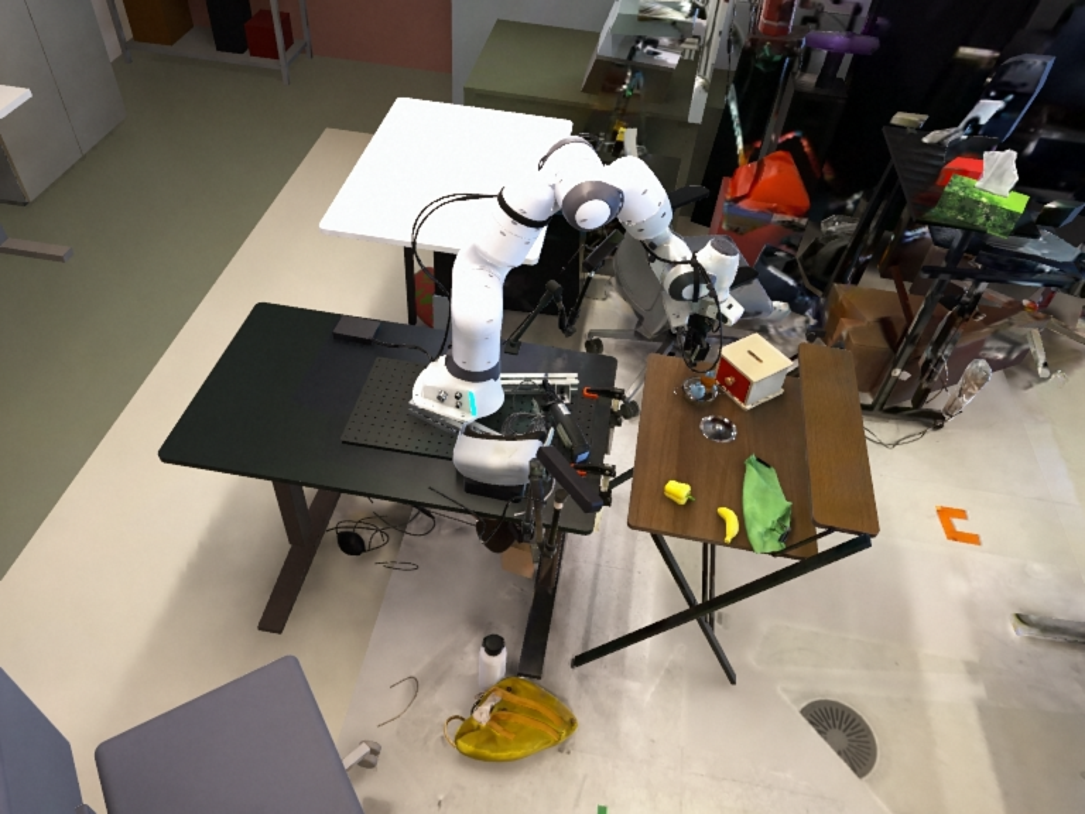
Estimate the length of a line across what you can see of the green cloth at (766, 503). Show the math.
Real size ≈ 11.6 cm
Endpoints: (743, 503), (792, 503)
Apparent size = 792 − 743 = 49 px
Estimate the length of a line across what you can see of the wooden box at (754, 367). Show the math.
Real size ≈ 18.2 cm
Endpoints: (730, 397), (772, 346)
Apparent size = √((772 − 730)² + (397 − 346)²) = 66 px
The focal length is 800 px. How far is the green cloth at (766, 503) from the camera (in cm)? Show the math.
Depth = focal length × real size ÷ apparent size = 800 × 11.6 ÷ 49 = 189.4 cm
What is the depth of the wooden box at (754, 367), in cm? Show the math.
Depth = focal length × real size ÷ apparent size = 800 × 18.2 ÷ 66 = 220.6 cm
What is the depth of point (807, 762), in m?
2.226
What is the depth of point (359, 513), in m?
2.698
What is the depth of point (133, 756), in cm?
165.5
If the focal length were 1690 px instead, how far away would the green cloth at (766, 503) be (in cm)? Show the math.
Depth = focal length × real size ÷ apparent size = 1690 × 11.6 ÷ 49 = 400.1 cm
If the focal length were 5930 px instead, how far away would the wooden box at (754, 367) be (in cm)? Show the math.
Depth = focal length × real size ÷ apparent size = 5930 × 18.2 ÷ 66 = 1635.2 cm
